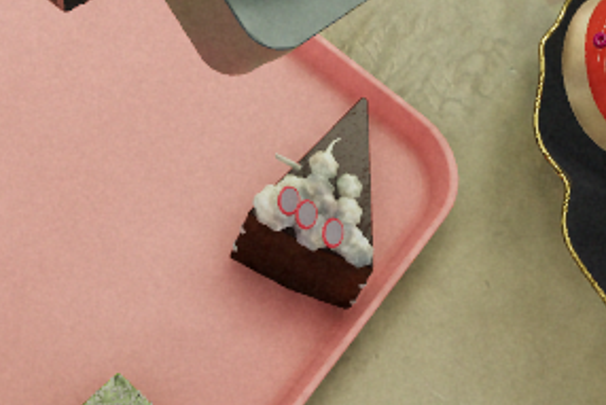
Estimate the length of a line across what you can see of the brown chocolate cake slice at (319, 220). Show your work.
Actual size ≈ 7.2 cm
Edge pixels: (288, 288), (368, 116)
Size in pixels = √((368 - 288)² + (288 - 116)²) = 190 px
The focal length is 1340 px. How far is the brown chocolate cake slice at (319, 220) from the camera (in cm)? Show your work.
Distance from the camera = focal length × actual size / size in pixels = 1340 × 7.2 / 190 = 50.8 cm
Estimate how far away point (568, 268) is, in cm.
53.9
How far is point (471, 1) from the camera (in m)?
0.587
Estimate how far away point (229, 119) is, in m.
0.521
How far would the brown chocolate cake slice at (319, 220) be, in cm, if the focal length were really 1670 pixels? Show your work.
Distance from the camera = focal length × actual size / size in pixels = 1670 × 7.2 / 190 = 63.3 cm
